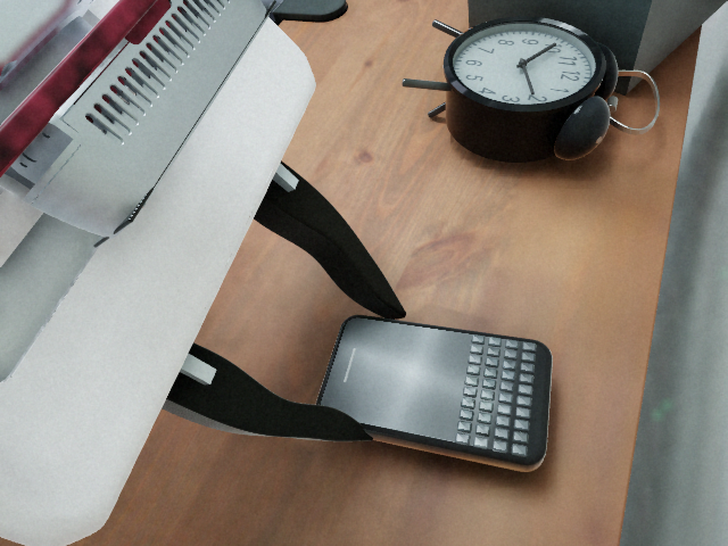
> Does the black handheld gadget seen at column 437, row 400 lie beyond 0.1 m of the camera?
Yes.
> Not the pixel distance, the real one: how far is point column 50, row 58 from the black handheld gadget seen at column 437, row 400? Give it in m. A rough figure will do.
0.18
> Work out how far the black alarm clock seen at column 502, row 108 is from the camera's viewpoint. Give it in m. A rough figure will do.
0.29
